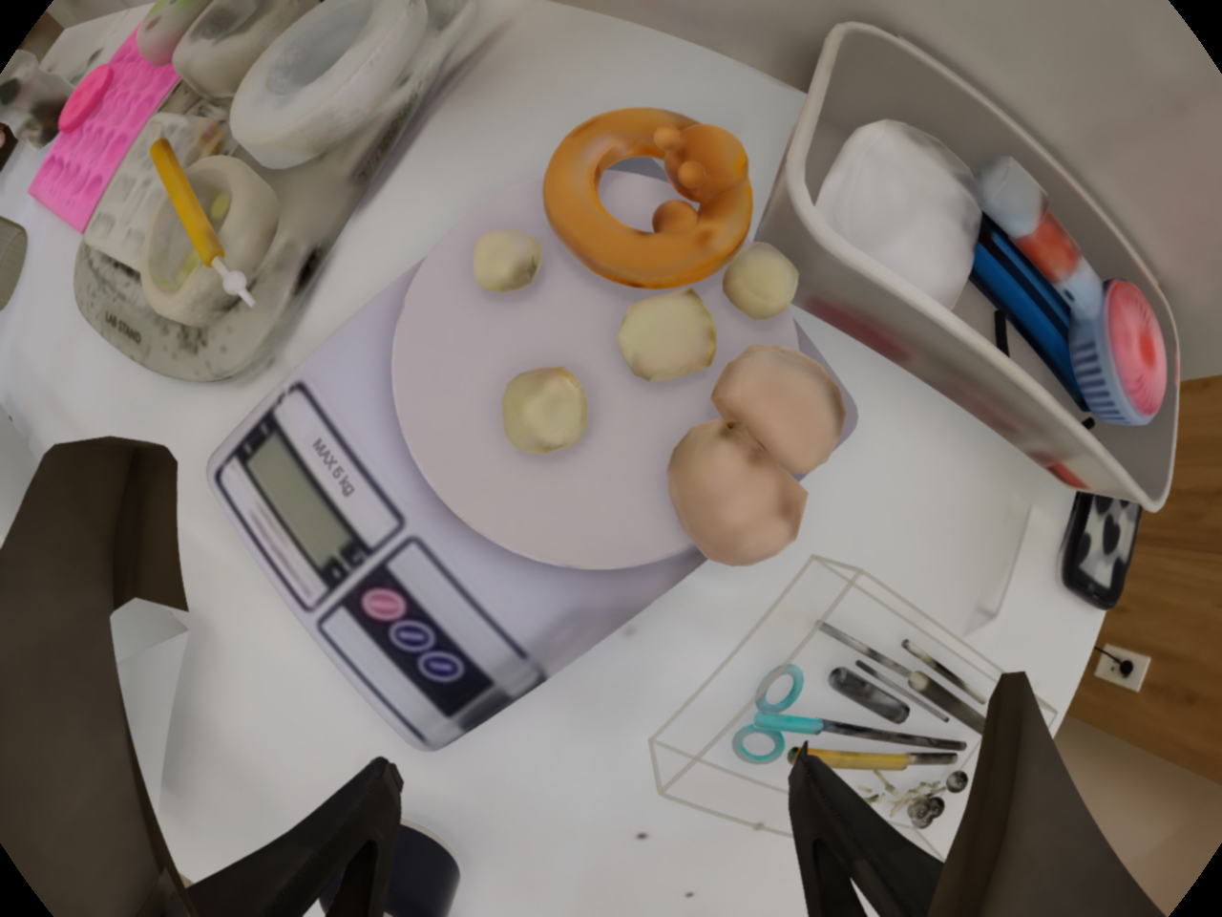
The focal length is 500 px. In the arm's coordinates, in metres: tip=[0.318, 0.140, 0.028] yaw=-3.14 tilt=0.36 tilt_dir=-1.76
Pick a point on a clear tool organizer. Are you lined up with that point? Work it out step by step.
Clear tool organizer: at (709, 714)
Spot straight below the gripper: (584, 666)
Gap right in the image ≈ 0.040 m
Gap up in the image ≈ -0.011 m
Image right, in the arm's axes = (cos(yaw), sin(yaw)) = (cos(-3.14), sin(-3.14)) = (-1.000, -0.002)
Image up, in the arm's axes = (-sin(yaw), cos(yaw)) = (0.002, -1.000)
Move = gap right · image right + gap up · image up = 0.040 · (-1.000, -0.002) + (-0.011) · (0.002, -1.000) = (-0.040, 0.011) m
Goal = tip + move = (0.318, 0.140) + (-0.040, 0.011) = (0.278, 0.151) m
Length of the move = √((-0.040)² + 0.011²) = 0.041 m
Lined up (within 0.02 m)? 0.041 ≥ 0.02, so no
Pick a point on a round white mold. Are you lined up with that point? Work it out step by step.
Round white mold: at (350, 53)
Spot straight below the gripper: (584, 666)
Gap right in the image ≈ -0.090 m
Gap up in the image ≈ 0.221 m
Image right, in the arm's axes = (cos(yaw), sin(yaw)) = (cos(-3.14), sin(-3.14)) = (-1.000, -0.002)
Image up, in the arm's axes = (-sin(yaw), cos(yaw)) = (0.002, -1.000)
Move = gap right · image right + gap up · image up = -0.090 · (-1.000, -0.002) + 0.221 · (0.002, -1.000) = (0.090, -0.221) m
Goal = tip + move = (0.318, 0.140) + (0.090, -0.221) = (0.408, -0.081) m
Length of the move = √(0.090² + (-0.221)²) = 0.239 m
Lined up (within 0.02 m)? 0.239 ≥ 0.02, so no
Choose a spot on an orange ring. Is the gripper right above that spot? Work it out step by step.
Orange ring: at (714, 171)
Spot straight below the gripper: (584, 666)
Gap right in the image ≈ 0.035 m
Gap up in the image ≈ 0.152 m
Image right, in the arm's axes = (cos(yaw), sin(yaw)) = (cos(-3.14), sin(-3.14)) = (-1.000, -0.002)
Image up, in the arm's axes = (-sin(yaw), cos(yaw)) = (0.002, -1.000)
Move = gap right · image right + gap up · image up = 0.035 · (-1.000, -0.002) + 0.152 · (0.002, -1.000) = (-0.035, -0.152) m
Goal = tip + move = (0.318, 0.140) + (-0.035, -0.152) = (0.283, -0.012) m
Length of the move = √((-0.035)² + (-0.152)²) = 0.156 m
Lined up (within 0.02 m)? 0.156 ≥ 0.02, so no
